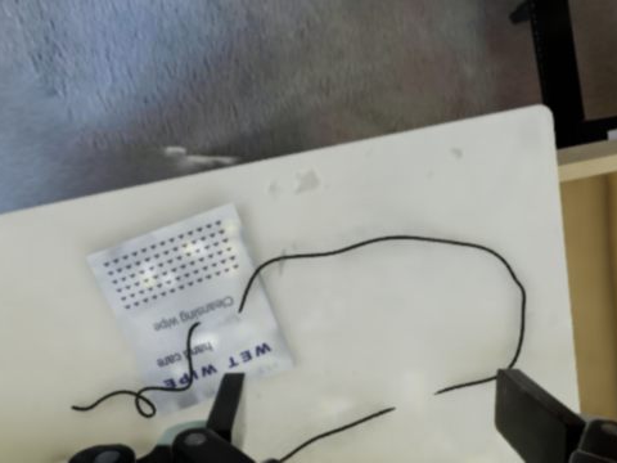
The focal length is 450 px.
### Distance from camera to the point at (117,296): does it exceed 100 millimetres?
Yes

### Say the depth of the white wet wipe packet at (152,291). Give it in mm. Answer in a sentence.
The camera's distance to the white wet wipe packet at (152,291) comes out to 193 millimetres.

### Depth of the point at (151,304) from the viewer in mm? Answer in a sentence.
The camera is separated from the point at (151,304) by 194 millimetres.

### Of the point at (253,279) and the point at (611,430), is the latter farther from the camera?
No

